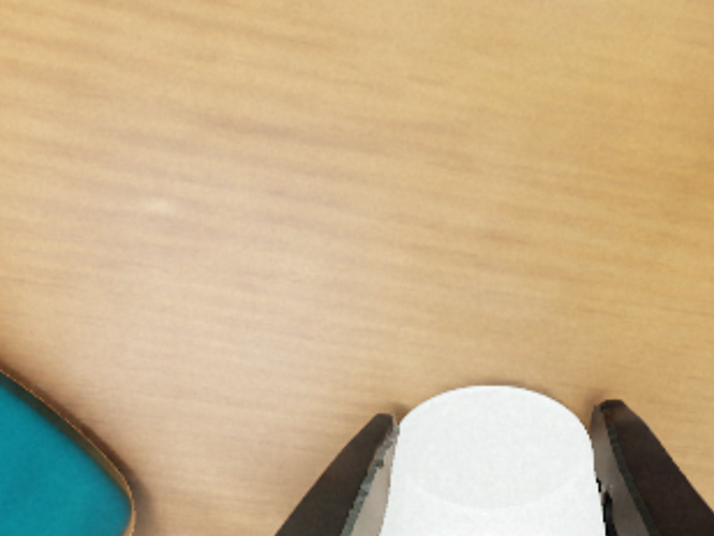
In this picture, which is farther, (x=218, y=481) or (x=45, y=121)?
(x=218, y=481)

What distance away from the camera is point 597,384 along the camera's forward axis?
112mm

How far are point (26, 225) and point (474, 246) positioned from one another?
0.065 meters

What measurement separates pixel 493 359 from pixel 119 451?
0.249 feet

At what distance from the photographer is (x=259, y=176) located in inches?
3.97

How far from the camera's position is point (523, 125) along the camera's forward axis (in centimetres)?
9.0

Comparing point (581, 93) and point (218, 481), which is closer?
point (581, 93)

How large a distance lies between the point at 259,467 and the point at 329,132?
7.2cm

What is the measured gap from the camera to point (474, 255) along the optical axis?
0.335 feet

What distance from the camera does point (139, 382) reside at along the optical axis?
0.421 ft

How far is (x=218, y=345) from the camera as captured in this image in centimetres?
12.0

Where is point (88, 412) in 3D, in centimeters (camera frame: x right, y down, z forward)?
(-4.7, 2.7, 13.5)

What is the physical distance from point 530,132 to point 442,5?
0.019 m

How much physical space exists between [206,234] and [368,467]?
0.042m

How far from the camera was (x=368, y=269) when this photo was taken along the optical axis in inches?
4.20

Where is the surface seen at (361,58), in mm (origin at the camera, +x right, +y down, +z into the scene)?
(1, -25, 89)

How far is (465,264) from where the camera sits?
103 mm

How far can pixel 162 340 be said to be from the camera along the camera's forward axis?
0.122 m

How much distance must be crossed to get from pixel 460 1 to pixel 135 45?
0.131 feet

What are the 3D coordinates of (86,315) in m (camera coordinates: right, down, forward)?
(-0.042, 0.008, 0.121)
